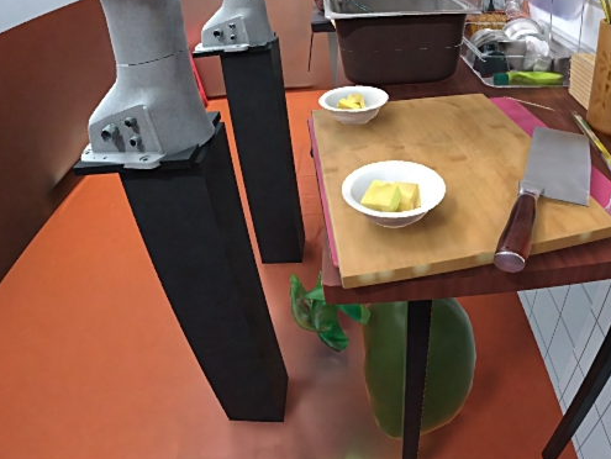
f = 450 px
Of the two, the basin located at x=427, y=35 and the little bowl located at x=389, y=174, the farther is the basin.
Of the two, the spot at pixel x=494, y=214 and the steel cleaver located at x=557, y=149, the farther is the steel cleaver located at x=557, y=149.
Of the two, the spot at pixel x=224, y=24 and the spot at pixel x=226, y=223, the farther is the spot at pixel x=224, y=24.
